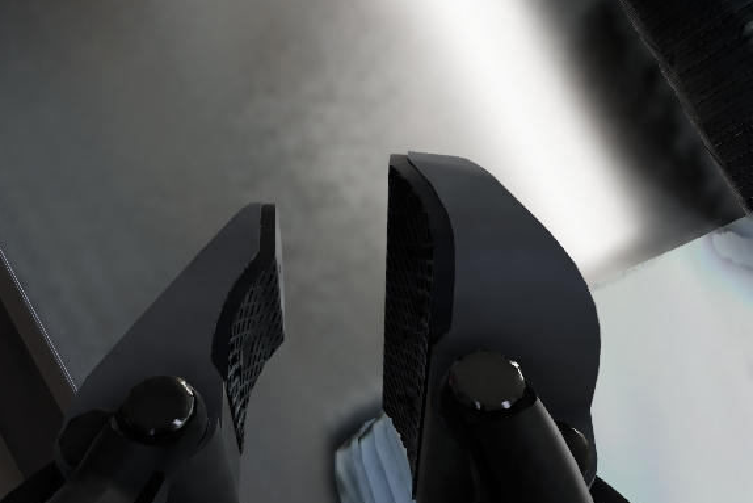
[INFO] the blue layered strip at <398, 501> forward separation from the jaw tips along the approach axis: 0.013 m
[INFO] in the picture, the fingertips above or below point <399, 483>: above
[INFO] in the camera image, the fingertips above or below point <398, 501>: above
